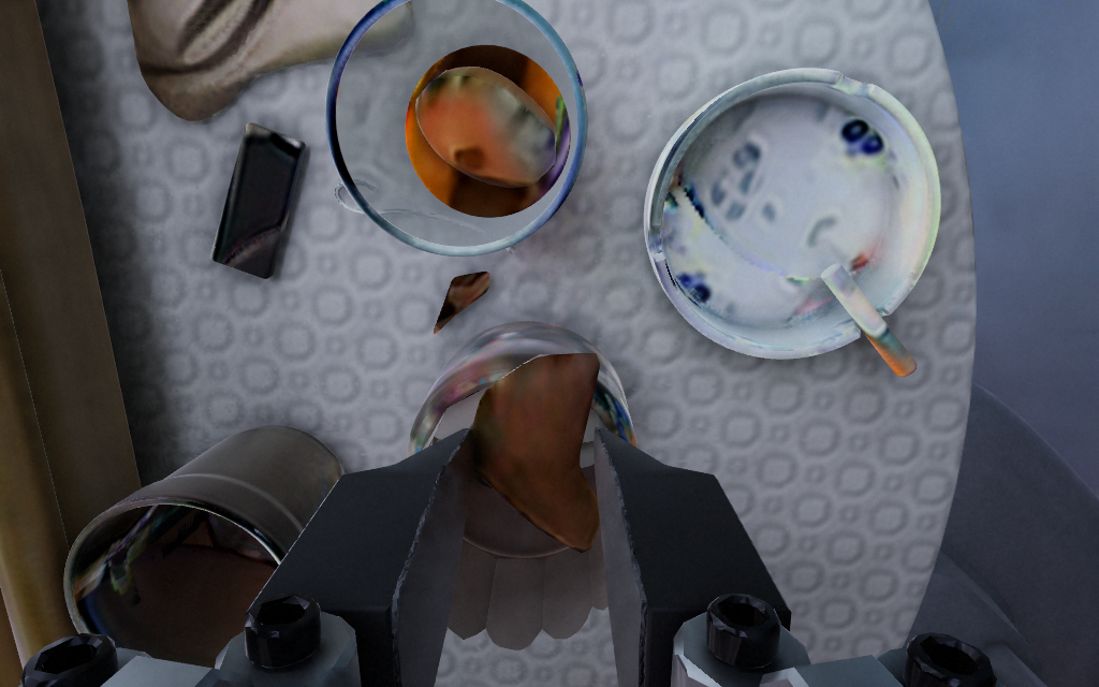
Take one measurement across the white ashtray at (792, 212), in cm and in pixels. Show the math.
Real size ~ 9.0 cm
Edges: (673, 302), (916, 120)
Apparent size = sqrt((916 - 673)**2 + (302 - 120)**2) = 304 px
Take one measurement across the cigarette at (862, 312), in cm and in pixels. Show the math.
Real size ~ 4.6 cm
Edges: (828, 267), (910, 374)
Apparent size = sqrt((910 - 828)**2 + (374 - 267)**2) = 135 px
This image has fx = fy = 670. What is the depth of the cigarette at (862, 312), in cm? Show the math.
Depth = focal length * real size / apparent size = 670 * 4.6 / 135 = 22.8 cm
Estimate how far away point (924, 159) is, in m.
0.202
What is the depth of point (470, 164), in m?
0.201
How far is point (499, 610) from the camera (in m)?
0.191
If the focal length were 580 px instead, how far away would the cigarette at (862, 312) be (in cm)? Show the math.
Depth = focal length * real size / apparent size = 580 * 4.6 / 135 = 19.8 cm
